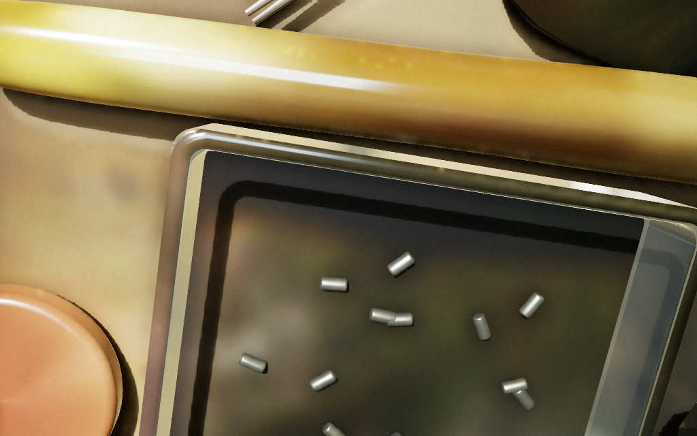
What depth does the camera see pixel (309, 180) at? (in cm) No need to be exact.

roughly 10 centimetres

Camera distance of pixel (421, 44)? (in cm) No need to be exact.

roughly 10 centimetres

I'd like the distance from the camera to pixel (474, 223). (in cm) No need to be exact.

roughly 11 centimetres

Need depth of pixel (76, 424) from the camera. (in cm) No need to be exact.

roughly 10 centimetres

